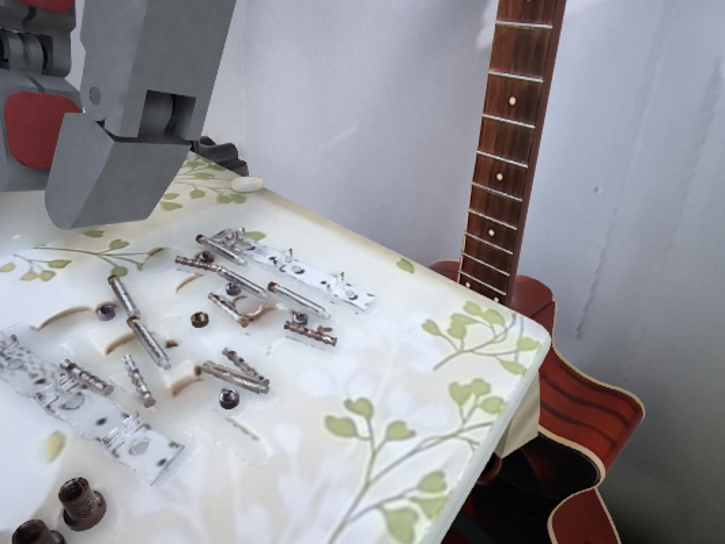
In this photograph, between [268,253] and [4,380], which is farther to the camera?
[268,253]

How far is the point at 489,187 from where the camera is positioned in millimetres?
361

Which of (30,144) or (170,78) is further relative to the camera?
(30,144)

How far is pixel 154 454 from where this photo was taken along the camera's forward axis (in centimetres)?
16.4

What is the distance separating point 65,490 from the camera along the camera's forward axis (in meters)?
0.14

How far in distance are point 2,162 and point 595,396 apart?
1.593ft

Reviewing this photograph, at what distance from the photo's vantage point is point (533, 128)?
0.32 m

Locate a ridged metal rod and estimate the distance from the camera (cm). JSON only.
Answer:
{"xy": [146, 399], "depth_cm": 17.9}

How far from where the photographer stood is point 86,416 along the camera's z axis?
0.17 m

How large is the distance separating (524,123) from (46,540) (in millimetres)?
325

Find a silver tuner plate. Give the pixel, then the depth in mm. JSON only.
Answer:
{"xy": [59, 385], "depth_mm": 180}

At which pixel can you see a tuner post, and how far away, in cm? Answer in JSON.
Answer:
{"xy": [286, 295], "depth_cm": 23.0}

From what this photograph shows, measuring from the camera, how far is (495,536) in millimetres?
541

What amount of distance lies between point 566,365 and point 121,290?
433 millimetres

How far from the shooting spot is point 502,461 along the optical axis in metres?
0.48

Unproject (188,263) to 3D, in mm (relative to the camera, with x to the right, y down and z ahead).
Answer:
(-89, -5, 245)

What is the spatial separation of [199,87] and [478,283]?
0.29 meters

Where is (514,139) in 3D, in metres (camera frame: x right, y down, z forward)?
(0.108, -0.094, 0.330)

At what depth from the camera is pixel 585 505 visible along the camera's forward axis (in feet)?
1.67

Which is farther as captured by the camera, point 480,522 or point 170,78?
point 480,522
